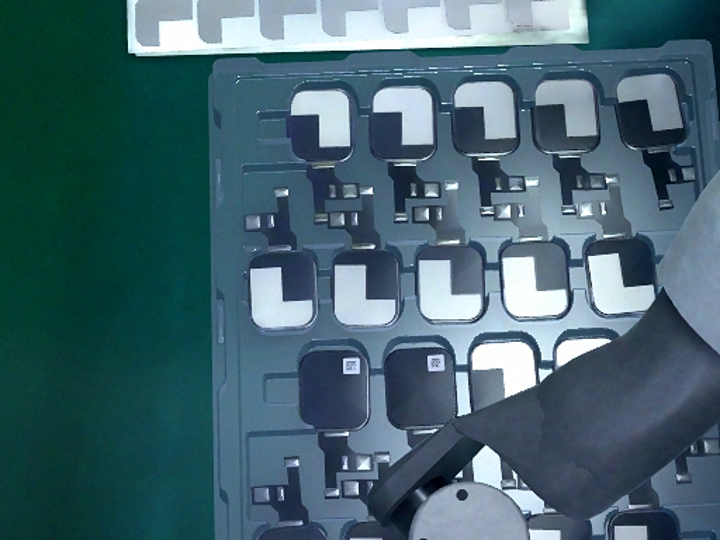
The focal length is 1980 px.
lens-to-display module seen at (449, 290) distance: 108.7 cm.
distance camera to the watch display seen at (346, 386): 107.0 cm.
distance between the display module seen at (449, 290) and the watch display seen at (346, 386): 7.8 cm.
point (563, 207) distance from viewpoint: 110.1 cm.
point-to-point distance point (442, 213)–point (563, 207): 6.7 cm.
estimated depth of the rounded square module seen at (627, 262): 109.1 cm.
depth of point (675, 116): 111.9 cm.
